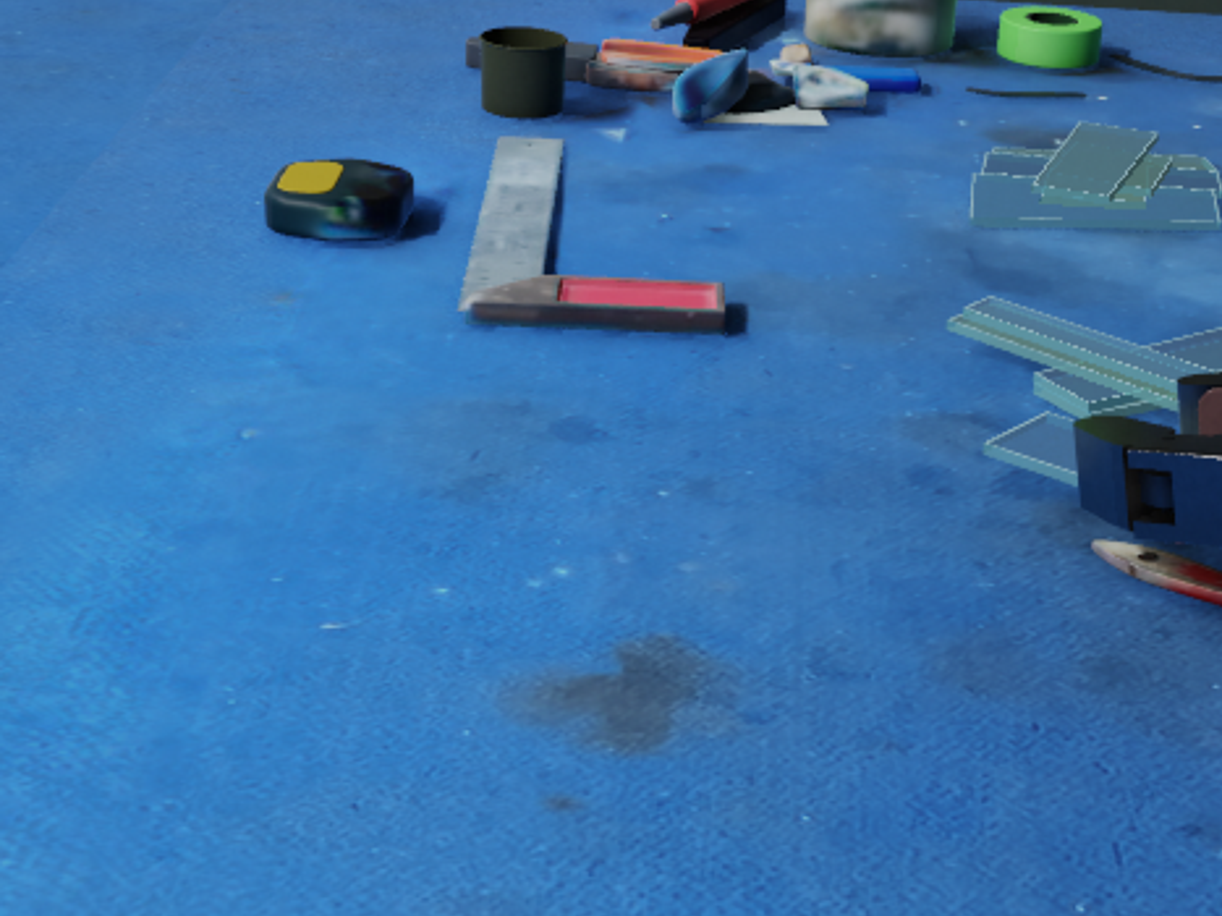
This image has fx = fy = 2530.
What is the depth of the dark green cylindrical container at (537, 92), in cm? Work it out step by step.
Actual span ≈ 5.0 cm
Edge pixels: (481, 73), (564, 73)
Span in pixels = 564 - 481 = 83 px
Depth = focal length · actual span / span in pixels = 2530 · 5.0 / 83 = 152.4 cm
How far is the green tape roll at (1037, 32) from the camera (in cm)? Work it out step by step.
Actual span ≈ 7.0 cm
Edge pixels: (999, 33), (1101, 42)
Span in pixels = √((1101 - 999)² + (42 - 33)²) = 102 px
Depth = focal length · actual span / span in pixels = 2530 · 7.0 / 102 = 173.6 cm
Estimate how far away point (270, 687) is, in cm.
88.5
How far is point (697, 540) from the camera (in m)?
1.014
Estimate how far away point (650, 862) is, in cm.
79.9
